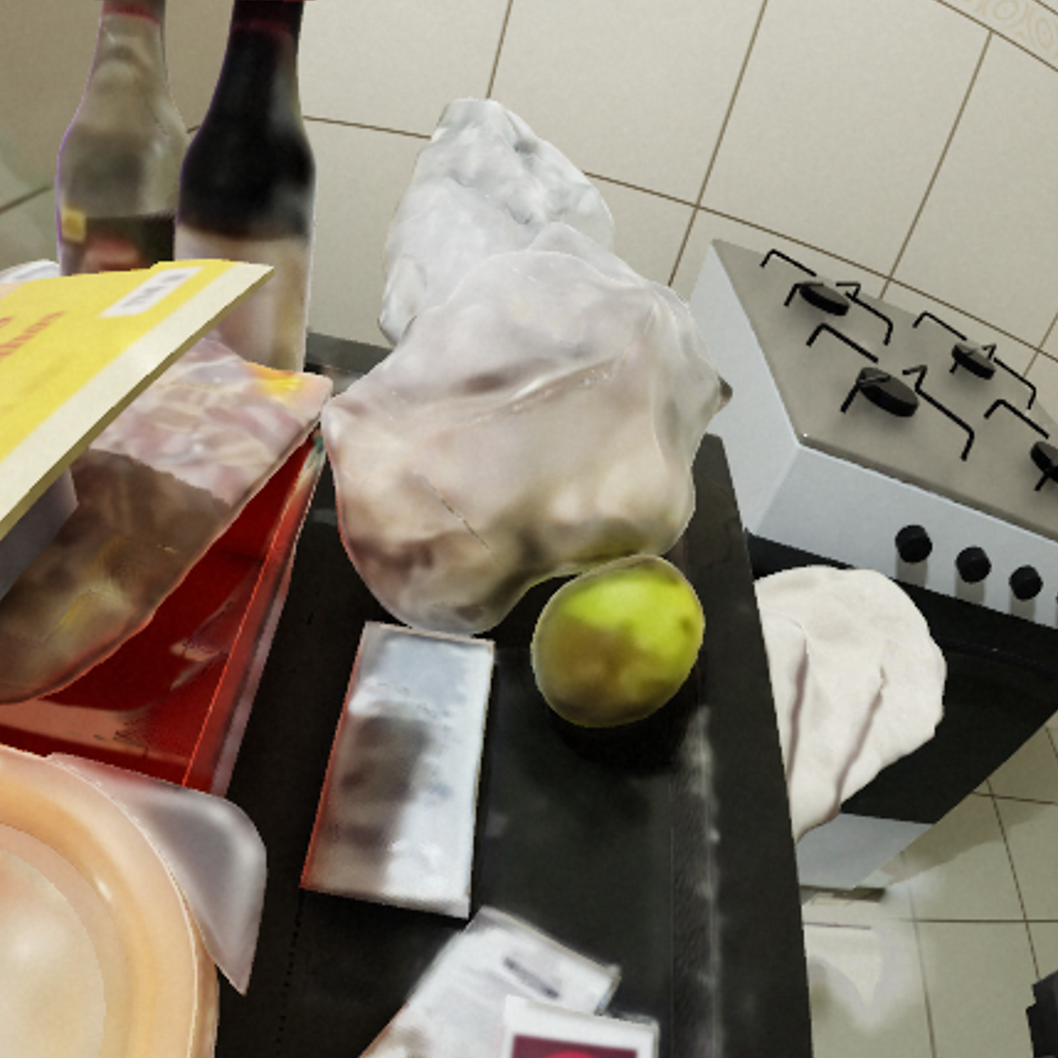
**In this image, is the green fruit at pixel [588, 627] narrower than 0.03 metres?**
no

**How wide is the white sachet at pixel [395, 795] from the gripper's point of view?**
That'd be about 0.036 metres.

